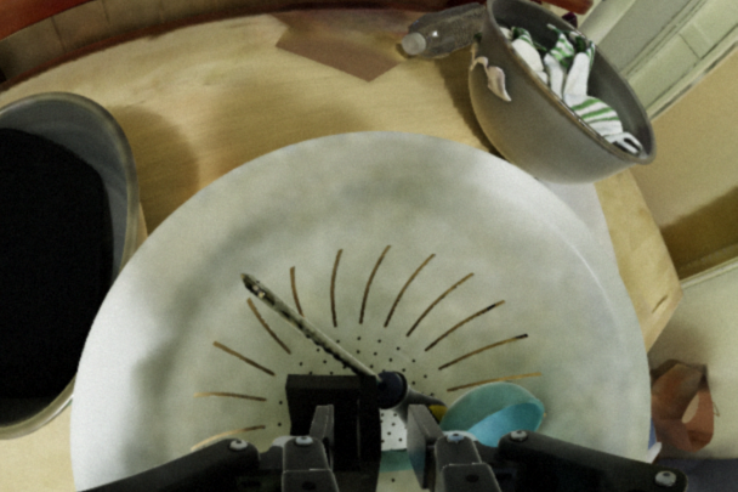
What lateral offset separates the screwdriver from the gripper's fingertips, in cm? Return JSON. Positive means left. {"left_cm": -1.5}
What lateral offset separates the flat brown sheet at pixel (338, 43) from the gripper's fingertips, in cm? Return JSON. Use signs: + is left. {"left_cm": 2.3}
What lateral offset separates point (78, 249) from the gripper's fingertips, in cm? Return JSON. Use signs: + is left. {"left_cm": 21.1}
What lateral offset separates point (506, 360) from the gripper's fingertips, in cm? Return JSON. Count left as positive. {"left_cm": -10.2}
What lateral offset separates point (493, 287) from the gripper's fingertips, in cm? Return JSON. Count left as positive. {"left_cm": -8.1}
